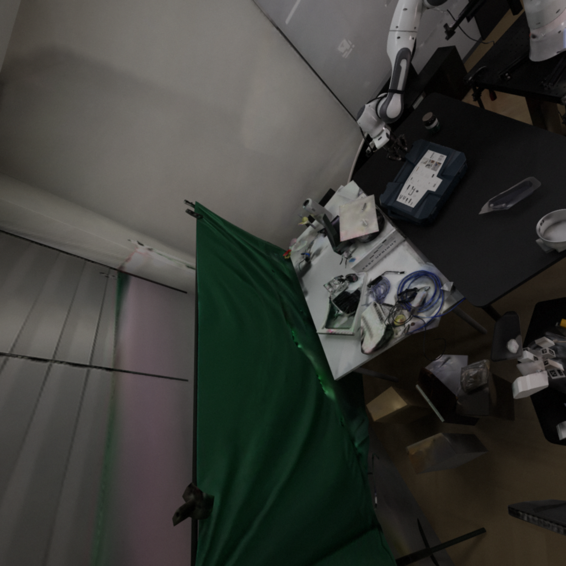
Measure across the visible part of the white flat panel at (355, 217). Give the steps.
Actual span ≈ 21.3 cm
Edge pixels: (339, 222), (376, 212)
Span in pixels = √((376 − 339)² + (222 − 212)²) = 38 px
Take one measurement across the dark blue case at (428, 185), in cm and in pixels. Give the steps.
Actual span ≈ 28.2 cm
Edge pixels: (401, 168), (448, 198)
Span in pixels = √((448 − 401)² + (198 − 168)²) = 56 px
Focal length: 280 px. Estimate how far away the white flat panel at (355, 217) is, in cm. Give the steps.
Depth = focal length × actual span ÷ span in pixels = 280 × 21.3 ÷ 38 = 156.9 cm
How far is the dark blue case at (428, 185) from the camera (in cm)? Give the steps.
Depth = focal length × actual span ÷ span in pixels = 280 × 28.2 ÷ 56 = 141.0 cm
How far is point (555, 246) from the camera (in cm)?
95.6
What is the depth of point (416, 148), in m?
1.42
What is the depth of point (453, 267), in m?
1.28
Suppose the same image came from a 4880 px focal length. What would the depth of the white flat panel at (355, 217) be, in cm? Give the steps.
Depth = focal length × actual span ÷ span in pixels = 4880 × 21.3 ÷ 38 = 2735.4 cm
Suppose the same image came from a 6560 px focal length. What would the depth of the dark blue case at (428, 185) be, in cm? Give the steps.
Depth = focal length × actual span ÷ span in pixels = 6560 × 28.2 ÷ 56 = 3303.4 cm
